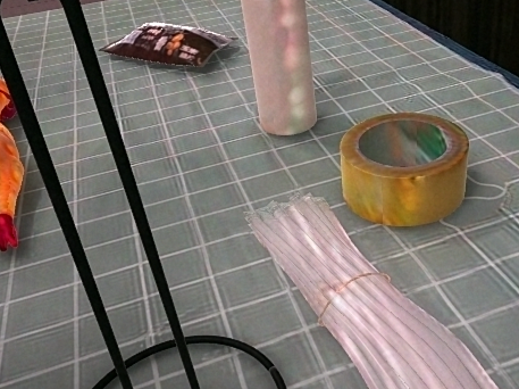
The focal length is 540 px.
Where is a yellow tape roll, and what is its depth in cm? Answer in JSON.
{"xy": [377, 173], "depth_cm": 41.3}
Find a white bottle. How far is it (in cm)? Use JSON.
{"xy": [276, 48], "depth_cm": 51.1}
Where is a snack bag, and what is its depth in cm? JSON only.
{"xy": [148, 42], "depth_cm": 75.6}
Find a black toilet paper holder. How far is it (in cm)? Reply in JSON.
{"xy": [41, 152], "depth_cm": 17.6}
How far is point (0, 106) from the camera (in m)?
0.61
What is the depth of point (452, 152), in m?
0.43
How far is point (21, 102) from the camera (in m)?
0.16
